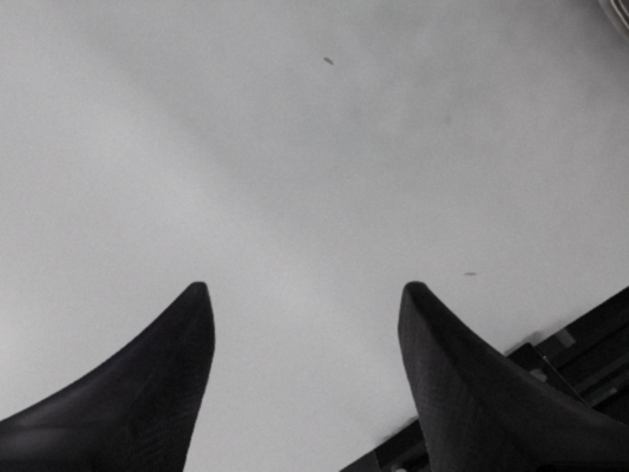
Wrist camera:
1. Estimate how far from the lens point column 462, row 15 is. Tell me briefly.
I'd say 16.6 cm.
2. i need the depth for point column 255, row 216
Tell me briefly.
Estimated at 19.2 cm.
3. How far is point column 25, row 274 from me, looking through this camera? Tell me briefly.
18.7 cm.
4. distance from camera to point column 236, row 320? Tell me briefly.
21.7 cm, roughly.
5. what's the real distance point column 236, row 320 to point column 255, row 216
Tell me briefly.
That's roughly 6.1 cm.
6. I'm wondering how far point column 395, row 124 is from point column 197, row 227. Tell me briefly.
Roughly 10.1 cm.
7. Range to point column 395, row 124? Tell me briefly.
The camera is 18.2 cm from point column 395, row 124.
